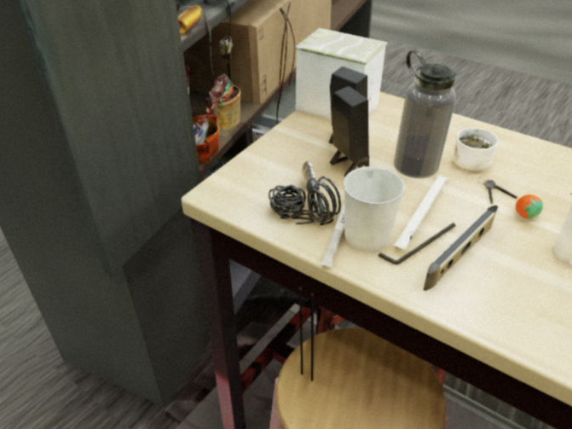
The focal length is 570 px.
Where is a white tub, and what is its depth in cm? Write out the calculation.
Location: (379, 197)
Edges: (373, 166), (376, 250)
Size in pixels = √((376 − 373)² + (250 − 166)²) = 84 px
Actual size ≈ 14.6 cm
Depth = focal length × actual size ÷ size in pixels = 570 × 14.6 ÷ 84 = 99.1 cm
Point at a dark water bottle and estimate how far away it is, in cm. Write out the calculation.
Location: (426, 128)
Edges: (399, 126), (446, 135)
Size in pixels = √((446 − 399)² + (135 − 126)²) = 48 px
Actual size ≈ 8.9 cm
Depth = focal length × actual size ÷ size in pixels = 570 × 8.9 ÷ 48 = 105.7 cm
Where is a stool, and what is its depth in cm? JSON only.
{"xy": [399, 421], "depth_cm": 110.9}
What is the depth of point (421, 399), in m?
1.142
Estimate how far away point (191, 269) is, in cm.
180.9
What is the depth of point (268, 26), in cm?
177.1
